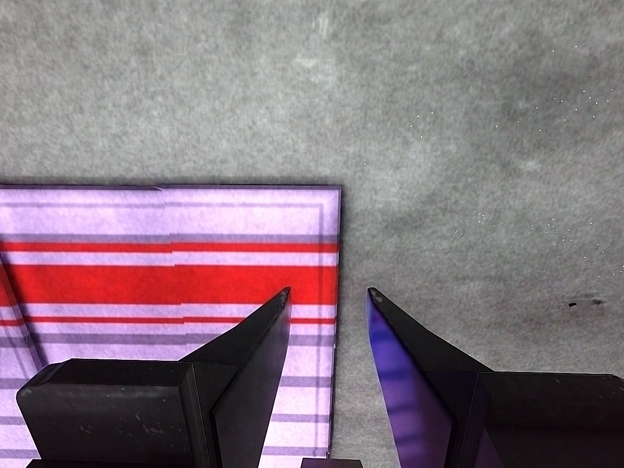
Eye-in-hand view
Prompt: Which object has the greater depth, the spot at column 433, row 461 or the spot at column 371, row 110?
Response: The spot at column 371, row 110

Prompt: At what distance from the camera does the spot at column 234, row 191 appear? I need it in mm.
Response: 134 mm

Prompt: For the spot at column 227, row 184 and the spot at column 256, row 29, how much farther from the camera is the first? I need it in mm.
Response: 21 mm

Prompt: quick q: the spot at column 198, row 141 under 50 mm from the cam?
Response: Nope

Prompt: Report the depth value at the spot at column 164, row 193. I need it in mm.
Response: 135 mm

